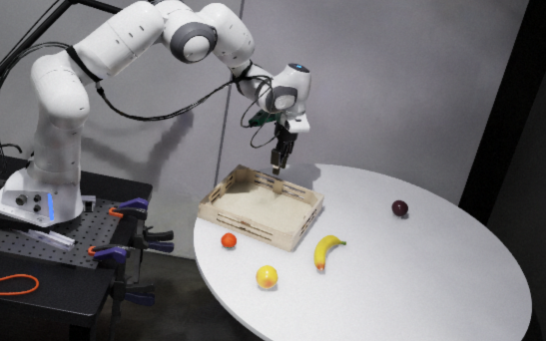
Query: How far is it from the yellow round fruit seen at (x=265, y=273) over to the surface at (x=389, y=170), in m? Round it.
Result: 1.1 m
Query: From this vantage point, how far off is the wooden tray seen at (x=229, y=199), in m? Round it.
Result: 2.2 m
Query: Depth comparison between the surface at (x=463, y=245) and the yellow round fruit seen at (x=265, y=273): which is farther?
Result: the surface at (x=463, y=245)
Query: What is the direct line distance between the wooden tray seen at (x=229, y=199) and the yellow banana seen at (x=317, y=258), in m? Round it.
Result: 0.4 m
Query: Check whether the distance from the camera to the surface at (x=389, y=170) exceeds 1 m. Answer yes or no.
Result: yes
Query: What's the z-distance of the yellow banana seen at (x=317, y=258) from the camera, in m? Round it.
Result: 2.0 m
